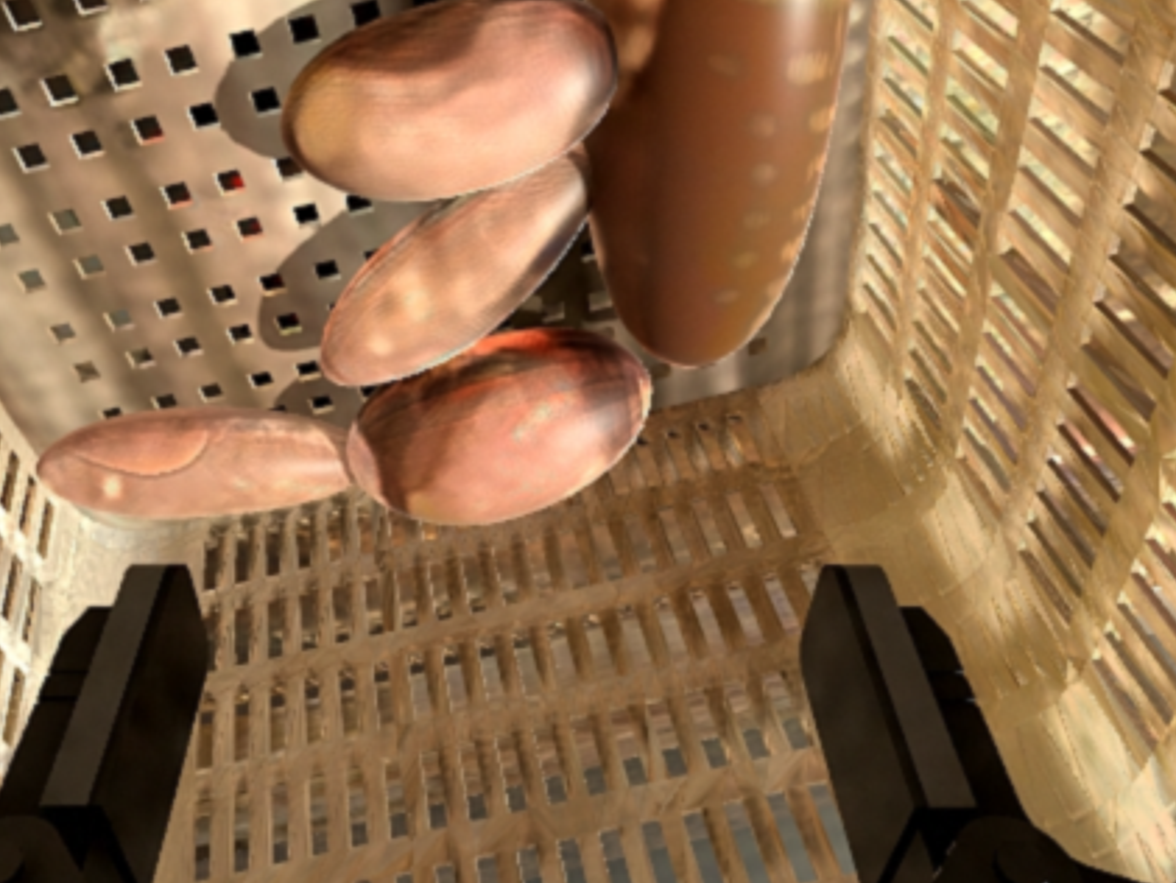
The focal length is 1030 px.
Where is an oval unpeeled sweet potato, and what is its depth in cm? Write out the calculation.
Location: (465, 76)
Endpoints: (282, 139), (617, 56)
Apparent size = √((617 - 282)² + (139 - 56)²) = 345 px
Actual size ≈ 9.9 cm
Distance from the camera = focal length × actual size / apparent size = 1030 × 9.9 / 345 = 29.6 cm
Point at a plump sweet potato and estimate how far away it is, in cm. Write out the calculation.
Location: (534, 417)
Endpoints: (366, 489), (642, 365)
Apparent size = √((642 - 366)² + (489 - 365)²) = 303 px
Actual size ≈ 11.2 cm
Distance from the camera = focal length × actual size / apparent size = 1030 × 11.2 / 303 = 38.1 cm
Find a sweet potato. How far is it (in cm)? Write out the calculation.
Location: (727, 51)
Endpoints: (617, 63), (840, 82)
Apparent size = √((840 - 617)² + (82 - 63)²) = 224 px
Actual size ≈ 6.2 cm
Distance from the camera = focal length × actual size / apparent size = 1030 × 6.2 / 224 = 28.5 cm
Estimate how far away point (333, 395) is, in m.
0.410
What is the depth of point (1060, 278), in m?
0.262
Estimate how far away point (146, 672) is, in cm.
12.2
